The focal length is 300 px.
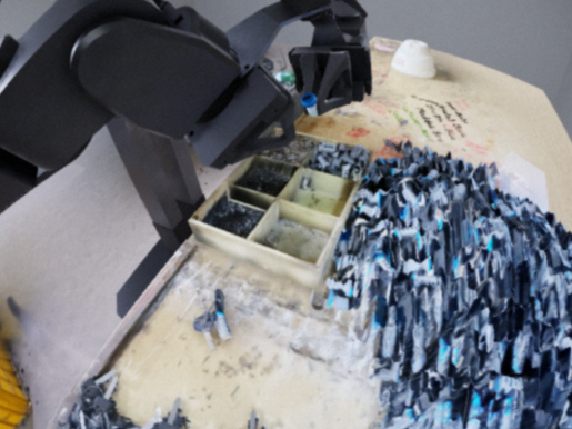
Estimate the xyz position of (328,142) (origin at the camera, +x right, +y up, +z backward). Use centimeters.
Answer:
(7.0, 11.9, -48.3)

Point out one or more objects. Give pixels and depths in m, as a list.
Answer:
- wooden compartment tray (298, 251): 0.375 m

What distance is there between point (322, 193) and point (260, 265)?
152mm

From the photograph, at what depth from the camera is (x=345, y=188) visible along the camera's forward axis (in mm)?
425

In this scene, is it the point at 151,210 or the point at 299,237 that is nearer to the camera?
the point at 299,237

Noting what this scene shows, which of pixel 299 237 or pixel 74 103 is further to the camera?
pixel 299 237

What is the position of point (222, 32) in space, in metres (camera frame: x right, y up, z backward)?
(-0.036, 0.105, -0.148)

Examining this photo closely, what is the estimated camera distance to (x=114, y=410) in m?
0.234

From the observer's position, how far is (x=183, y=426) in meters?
0.227

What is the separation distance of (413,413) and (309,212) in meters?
0.265

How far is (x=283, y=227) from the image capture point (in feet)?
1.326

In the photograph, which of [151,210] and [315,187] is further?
[151,210]

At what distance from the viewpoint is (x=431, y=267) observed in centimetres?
28.8

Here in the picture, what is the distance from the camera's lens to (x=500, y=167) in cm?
48.3

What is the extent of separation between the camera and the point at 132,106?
0.403 ft

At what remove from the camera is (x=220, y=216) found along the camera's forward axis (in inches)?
16.28

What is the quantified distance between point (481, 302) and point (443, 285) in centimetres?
4.7

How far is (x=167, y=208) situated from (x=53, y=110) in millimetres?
604
